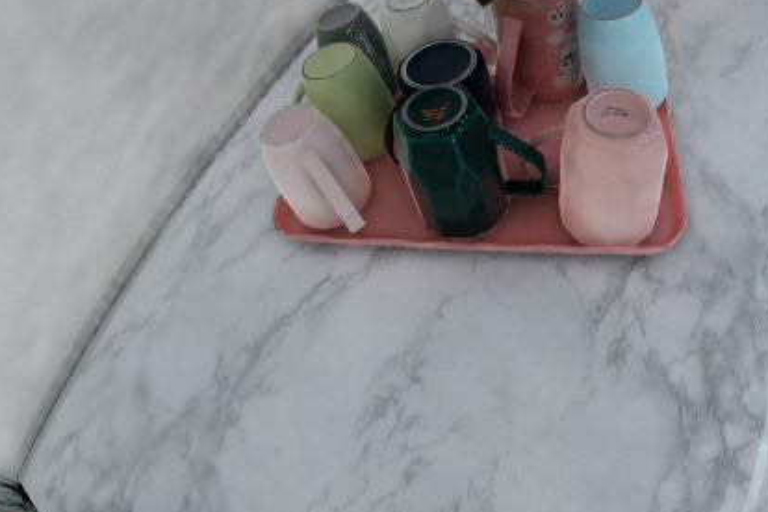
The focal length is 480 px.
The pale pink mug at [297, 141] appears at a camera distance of 15.0 in.
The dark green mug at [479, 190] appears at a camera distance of 14.0 in.
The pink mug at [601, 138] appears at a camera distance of 11.1 in.
